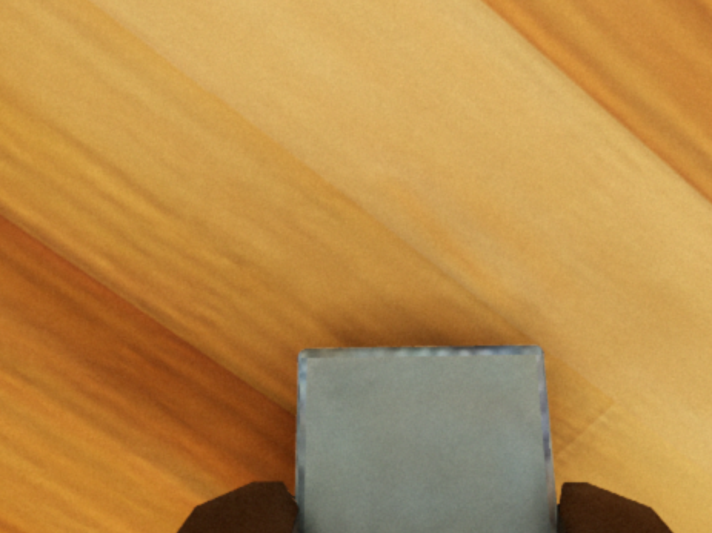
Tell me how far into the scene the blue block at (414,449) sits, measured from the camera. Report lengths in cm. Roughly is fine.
10 cm.
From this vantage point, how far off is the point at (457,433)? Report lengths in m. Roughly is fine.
0.10 m.
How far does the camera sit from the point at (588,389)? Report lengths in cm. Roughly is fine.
13 cm.
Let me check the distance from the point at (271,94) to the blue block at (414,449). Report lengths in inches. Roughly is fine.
2 in.
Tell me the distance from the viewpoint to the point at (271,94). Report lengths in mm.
110 mm.
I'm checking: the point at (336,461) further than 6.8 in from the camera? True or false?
False.
